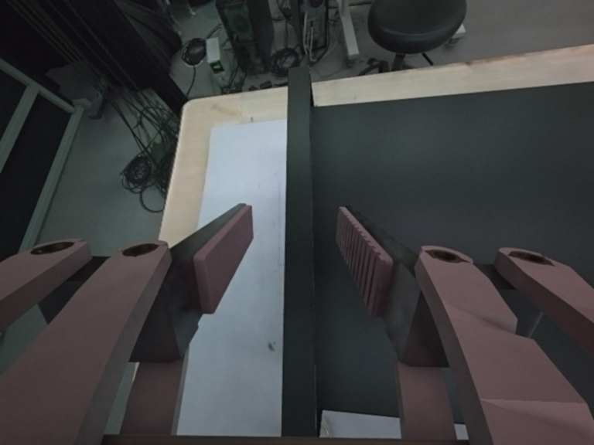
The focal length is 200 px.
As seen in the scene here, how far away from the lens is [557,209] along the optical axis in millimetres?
120

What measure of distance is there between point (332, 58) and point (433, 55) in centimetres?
57.8

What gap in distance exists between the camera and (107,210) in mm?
1159

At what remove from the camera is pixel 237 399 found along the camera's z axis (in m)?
0.244

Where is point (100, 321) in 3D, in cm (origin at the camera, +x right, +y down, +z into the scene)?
(-2.4, 1.2, 2.4)

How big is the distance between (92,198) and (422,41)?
71.34 inches

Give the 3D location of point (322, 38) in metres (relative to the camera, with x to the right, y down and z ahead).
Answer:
(0.156, -1.142, 1.219)

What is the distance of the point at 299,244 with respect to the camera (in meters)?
0.101

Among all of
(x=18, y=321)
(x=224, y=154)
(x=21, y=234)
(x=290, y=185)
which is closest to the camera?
(x=290, y=185)

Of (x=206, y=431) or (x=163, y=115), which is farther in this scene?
(x=163, y=115)

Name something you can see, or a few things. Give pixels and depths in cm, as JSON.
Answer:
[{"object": "power supply", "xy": [218, 61], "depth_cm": 116.7}]

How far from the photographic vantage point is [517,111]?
14.1 centimetres

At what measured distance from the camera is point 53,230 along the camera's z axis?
3.855 ft

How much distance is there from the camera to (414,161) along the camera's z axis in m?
0.140

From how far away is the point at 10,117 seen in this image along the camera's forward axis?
3.603ft

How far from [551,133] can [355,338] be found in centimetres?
19.0

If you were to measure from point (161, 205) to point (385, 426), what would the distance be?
1293 millimetres

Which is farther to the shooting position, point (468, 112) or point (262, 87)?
point (262, 87)
